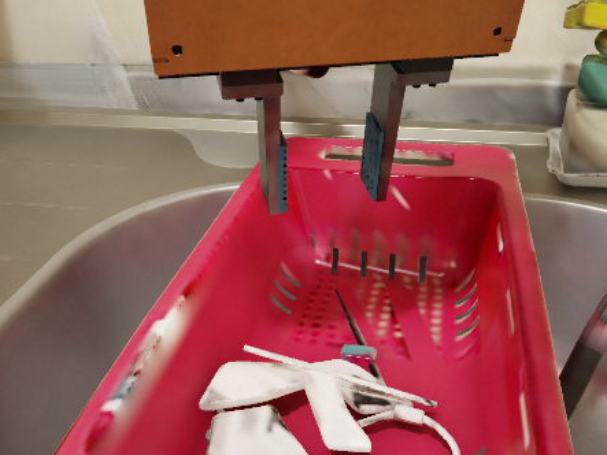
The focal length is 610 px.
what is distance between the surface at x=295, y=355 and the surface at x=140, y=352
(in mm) Roughly 123 mm.
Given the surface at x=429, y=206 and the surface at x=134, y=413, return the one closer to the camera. The surface at x=134, y=413 is closest.
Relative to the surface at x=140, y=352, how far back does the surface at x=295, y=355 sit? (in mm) It's 97 mm farther away.
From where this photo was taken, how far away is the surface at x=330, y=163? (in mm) About 466 mm from the camera.
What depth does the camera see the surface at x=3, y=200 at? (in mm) 471 mm or so.
